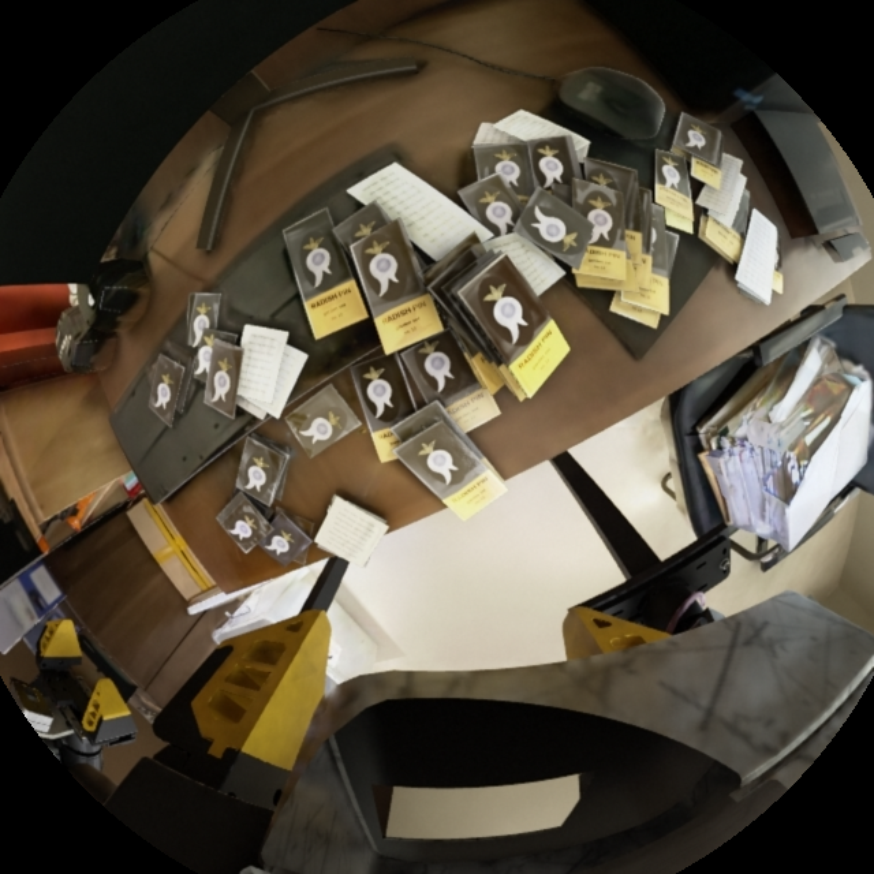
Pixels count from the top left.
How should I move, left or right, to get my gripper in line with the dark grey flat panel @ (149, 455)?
Left!

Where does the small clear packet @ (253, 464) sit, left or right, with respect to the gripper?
The answer is left.

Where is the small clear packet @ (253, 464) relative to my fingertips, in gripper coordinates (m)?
It's 0.172 metres left, 0.052 metres down and 0.174 metres forward in the gripper's frame.

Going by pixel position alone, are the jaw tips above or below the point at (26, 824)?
In the photo, the jaw tips are above the point at (26, 824).

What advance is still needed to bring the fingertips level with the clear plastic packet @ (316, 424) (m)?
0.185 metres forward.

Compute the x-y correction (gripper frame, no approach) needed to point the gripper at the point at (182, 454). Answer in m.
In the gripper frame, pointing the fingers straight at the point at (182, 454) calls for a shift of 0.260 metres left and 0.043 metres down.

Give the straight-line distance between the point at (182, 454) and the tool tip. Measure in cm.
31.7 centimetres, roughly.

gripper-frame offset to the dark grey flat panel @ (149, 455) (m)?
Using the gripper's own axes, the move from the fingertips to the dark grey flat panel @ (149, 455) is 0.320 metres left, 0.048 metres down and 0.178 metres forward.

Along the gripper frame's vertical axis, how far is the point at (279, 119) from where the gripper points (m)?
The TCP, moving up or down in gripper coordinates to center on the point at (279, 119), needs to go 0.273 metres up.

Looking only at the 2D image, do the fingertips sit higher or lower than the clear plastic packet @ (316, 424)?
In the 2D image, the fingertips appear lower than the clear plastic packet @ (316, 424).

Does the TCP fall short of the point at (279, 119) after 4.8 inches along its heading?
Yes

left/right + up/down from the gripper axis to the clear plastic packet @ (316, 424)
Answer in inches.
The alignment correction needed for the clear plastic packet @ (316, 424) in the gripper's frame is 4.1 inches left and 0.7 inches down.

